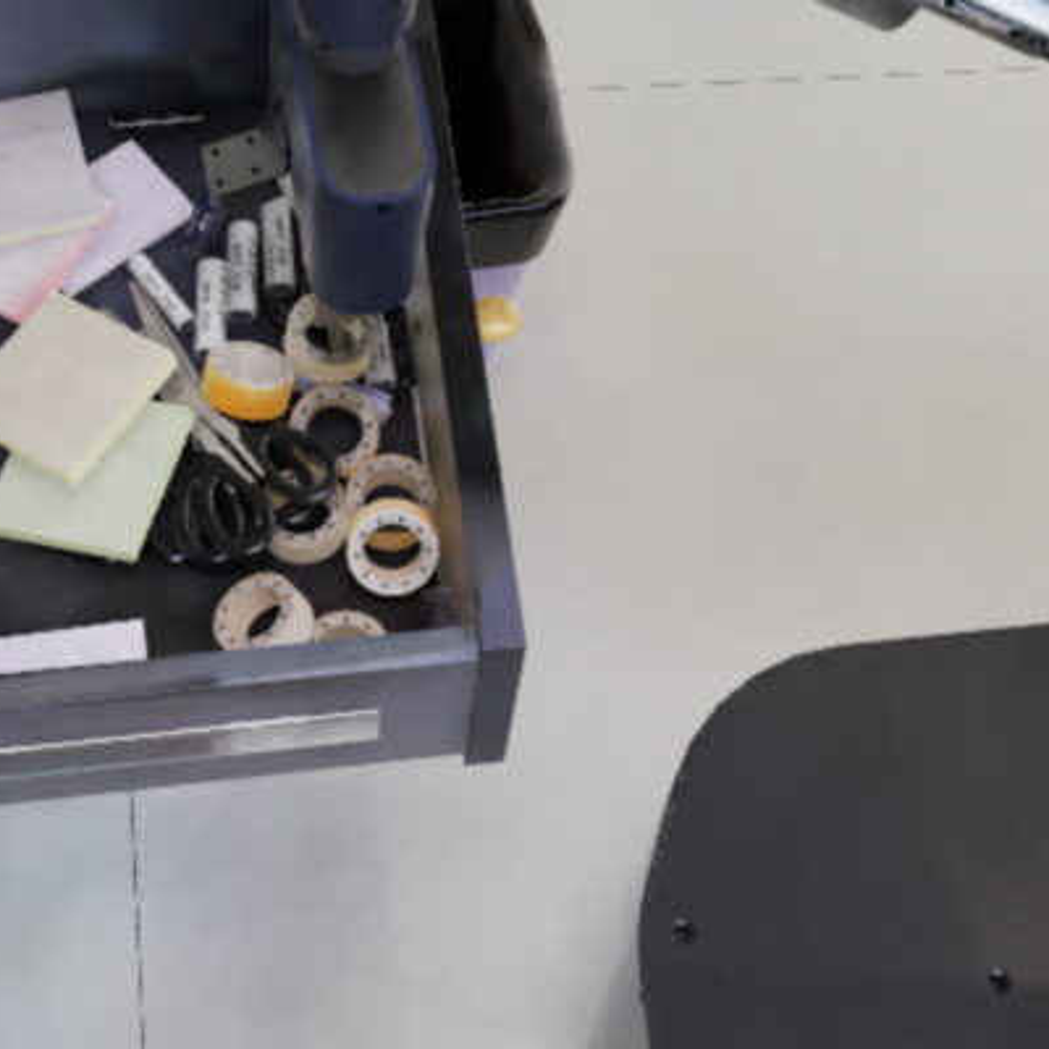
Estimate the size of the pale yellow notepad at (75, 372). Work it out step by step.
Actual size ~ 7.8 cm
Edges: (9, 451), (117, 322)
Size in pixels = sqrt((117 - 9)**2 + (451 - 322)**2) = 168 px
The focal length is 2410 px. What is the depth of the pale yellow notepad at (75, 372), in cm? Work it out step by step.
Distance = focal length * actual size / size in pixels = 2410 * 7.8 / 168 = 111.9 cm
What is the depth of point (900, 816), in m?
1.252
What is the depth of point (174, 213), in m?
1.170
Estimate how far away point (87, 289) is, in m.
1.154
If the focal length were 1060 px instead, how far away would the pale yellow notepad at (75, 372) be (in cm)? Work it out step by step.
Distance = focal length * actual size / size in pixels = 1060 * 7.8 / 168 = 49.2 cm
